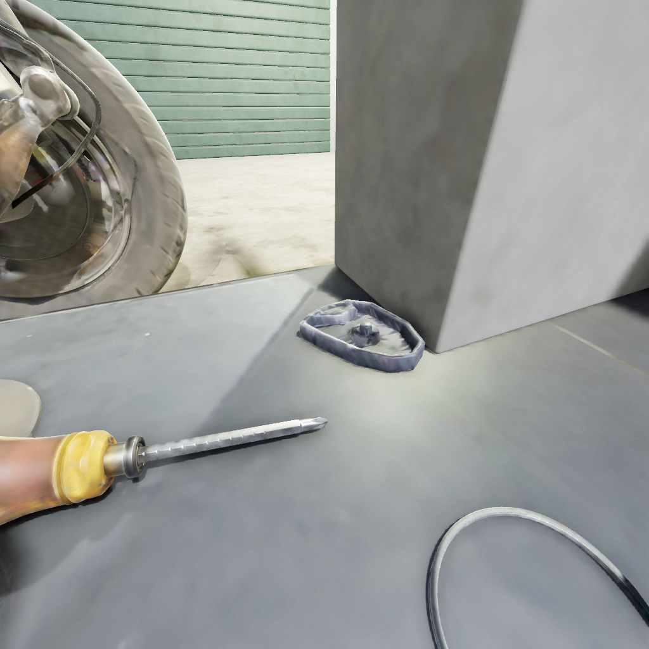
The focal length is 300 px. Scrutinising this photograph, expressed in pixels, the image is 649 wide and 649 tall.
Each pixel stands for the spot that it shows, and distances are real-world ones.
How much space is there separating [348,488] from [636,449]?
125 millimetres

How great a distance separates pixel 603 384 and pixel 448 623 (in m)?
0.145

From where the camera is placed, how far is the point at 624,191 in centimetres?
16.6

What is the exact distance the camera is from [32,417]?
0.468 feet

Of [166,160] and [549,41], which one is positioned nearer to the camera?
[549,41]

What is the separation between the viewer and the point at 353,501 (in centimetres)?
11.2

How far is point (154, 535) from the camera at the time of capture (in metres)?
0.103

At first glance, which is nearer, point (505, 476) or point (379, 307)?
point (505, 476)

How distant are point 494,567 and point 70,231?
0.570 meters

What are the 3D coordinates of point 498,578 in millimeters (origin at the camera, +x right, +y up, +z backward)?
(54, -78, -93)

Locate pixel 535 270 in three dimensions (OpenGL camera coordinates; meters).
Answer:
(0.121, 0.031, -0.172)

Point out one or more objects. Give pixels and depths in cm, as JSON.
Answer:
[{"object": "thin curved strip", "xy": [450, 531], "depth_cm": 10.1}]

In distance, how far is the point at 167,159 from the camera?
0.426 metres

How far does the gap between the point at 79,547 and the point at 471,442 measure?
0.151 meters

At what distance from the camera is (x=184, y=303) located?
0.767ft

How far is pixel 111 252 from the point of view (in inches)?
17.92

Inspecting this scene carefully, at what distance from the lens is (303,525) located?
0.346 feet

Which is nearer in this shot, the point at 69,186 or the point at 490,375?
the point at 490,375
